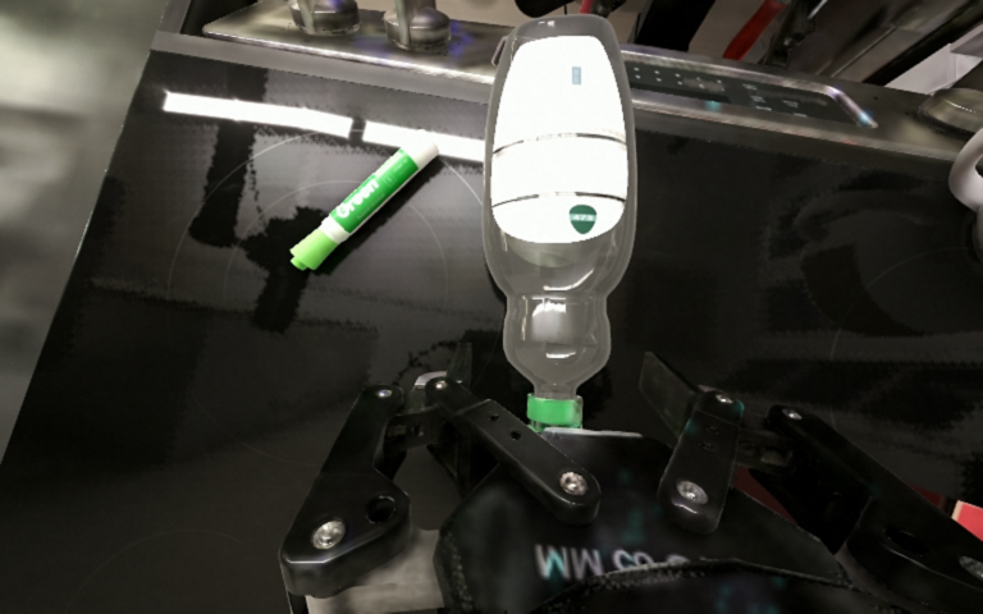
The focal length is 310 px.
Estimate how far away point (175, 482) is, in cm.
19.6
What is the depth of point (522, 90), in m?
0.172
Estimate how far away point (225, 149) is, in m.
0.223
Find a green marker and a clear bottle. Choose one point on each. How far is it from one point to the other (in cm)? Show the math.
Green marker: at (378, 192), depth ≈ 20.0 cm
Clear bottle: at (568, 97), depth ≈ 16.4 cm
Offset in the image plane ≈ 12.1 cm
Depth offset = 20.0 - 16.4 = 3.6 cm
Total distance = √(offset in the image plane² + depth offset²) = √(12.1² + 3.6²) = 12.6 cm
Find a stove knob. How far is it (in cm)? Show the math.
Location: (426, 27)
Opposite edges: (383, 22), (450, 22)
Size in pixels = 450 - 383 = 67 px
Actual size ≈ 5.0 cm
Distance = focal length · actual size / size in pixels = 310 · 5.0 / 67 = 23.1 cm
